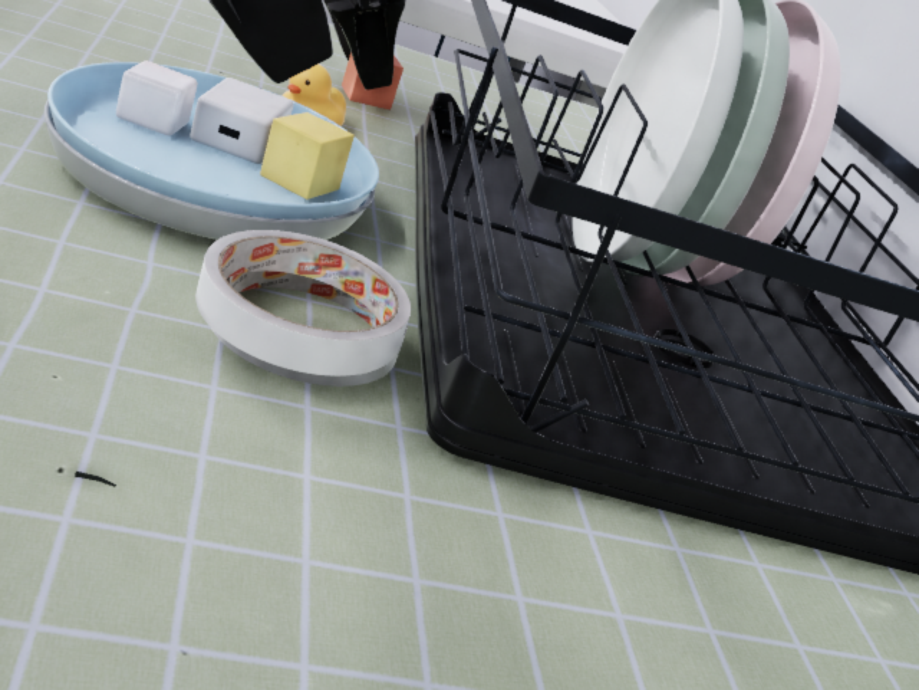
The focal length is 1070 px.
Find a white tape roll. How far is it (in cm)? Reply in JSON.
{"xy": [266, 250], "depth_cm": 49.1}
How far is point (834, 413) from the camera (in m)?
0.54
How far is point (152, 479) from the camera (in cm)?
37.6
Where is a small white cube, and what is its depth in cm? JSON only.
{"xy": [162, 99], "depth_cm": 60.0}
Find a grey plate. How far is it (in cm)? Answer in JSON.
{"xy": [129, 197], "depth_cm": 52.8}
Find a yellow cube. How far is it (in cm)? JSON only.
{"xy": [296, 163], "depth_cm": 59.2}
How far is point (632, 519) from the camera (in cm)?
45.4
